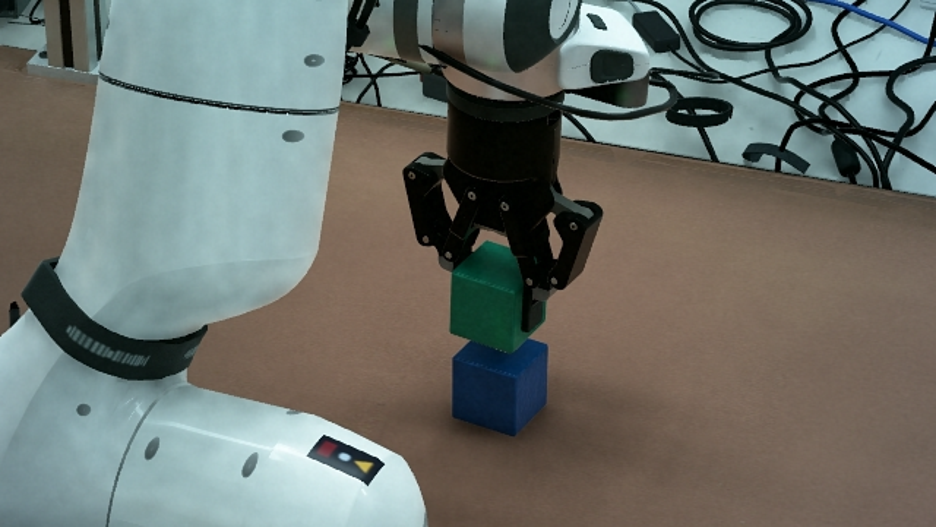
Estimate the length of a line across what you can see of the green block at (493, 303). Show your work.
Physical size ≈ 7.0 cm
Endpoints: (456, 266), (527, 338)
Size in the image = √((527 − 456)² + (338 − 266)²) = 101 px
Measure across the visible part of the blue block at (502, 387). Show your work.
Physical size ≈ 6.7 cm
Endpoints: (452, 387), (546, 387)
Size in the image = 546 − 452 = 94 px
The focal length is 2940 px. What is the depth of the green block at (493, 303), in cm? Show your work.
Depth = focal length × physical size ÷ size in the image = 2940 × 7.0 ÷ 101 = 203.8 cm
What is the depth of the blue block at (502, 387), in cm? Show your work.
Depth = focal length × physical size ÷ size in the image = 2940 × 6.7 ÷ 94 = 209.6 cm
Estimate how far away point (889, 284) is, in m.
2.196
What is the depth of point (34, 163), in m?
2.349
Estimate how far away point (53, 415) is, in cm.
132.5
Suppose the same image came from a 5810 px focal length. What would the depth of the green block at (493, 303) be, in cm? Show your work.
Depth = focal length × physical size ÷ size in the image = 5810 × 7.0 ÷ 101 = 402.7 cm
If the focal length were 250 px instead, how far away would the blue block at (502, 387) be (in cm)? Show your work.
Depth = focal length × physical size ÷ size in the image = 250 × 6.7 ÷ 94 = 17.8 cm
